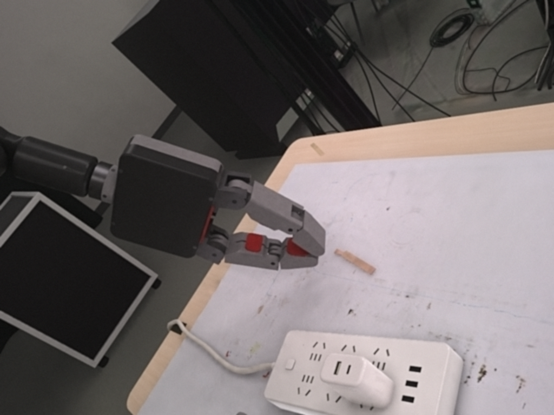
If I drew a straight line from the light wooden stick @ (x=363, y=264) to the white wall charger @ (x=354, y=369), how long would it be?
A) 206 mm
B) 33 mm
C) 112 mm
D) 60 mm
Answer: A
If I drew a straight line from the white power strip cord @ (x=211, y=353) to the point at (x=529, y=26), how long would it be?
A) 2949 mm
B) 1922 mm
Answer: B
If I drew a straight line from the point at (x=286, y=192) to the point at (x=124, y=201), how long would it be?
A) 216 mm
B) 577 mm
C) 353 mm
D) 132 mm
Answer: C
If I drew a straight line from the point at (x=515, y=129) to the point at (x=446, y=414), how long would it be?
A) 1414 mm
B) 726 mm
C) 2751 mm
D) 373 mm
Answer: D
